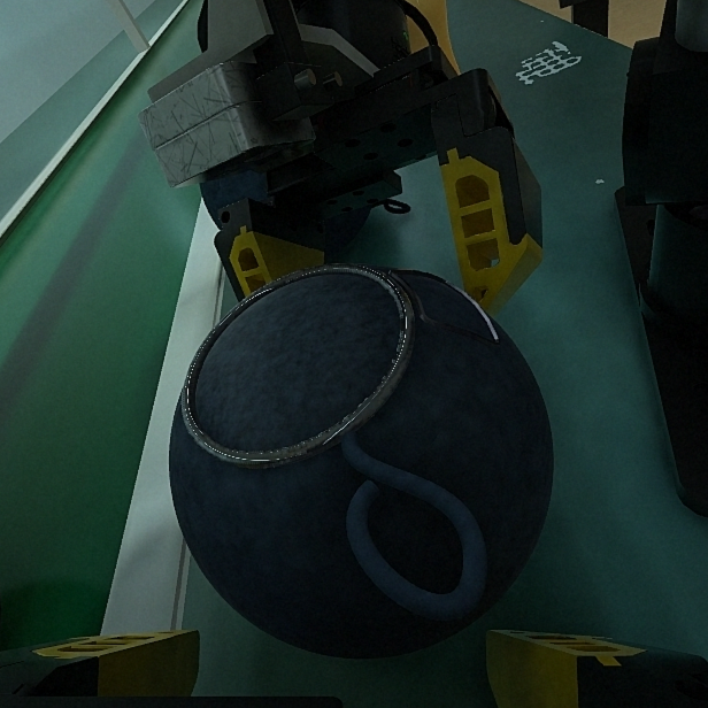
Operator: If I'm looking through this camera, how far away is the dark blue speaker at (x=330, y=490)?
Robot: ~0.106 meters
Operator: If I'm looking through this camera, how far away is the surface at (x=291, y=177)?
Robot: ~0.226 meters
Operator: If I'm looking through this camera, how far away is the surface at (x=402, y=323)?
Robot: ~0.120 meters
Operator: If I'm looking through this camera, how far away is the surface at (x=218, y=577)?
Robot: ~0.125 meters
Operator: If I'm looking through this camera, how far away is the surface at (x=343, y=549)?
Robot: ~0.106 meters
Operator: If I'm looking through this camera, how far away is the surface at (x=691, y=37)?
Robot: ~0.104 meters
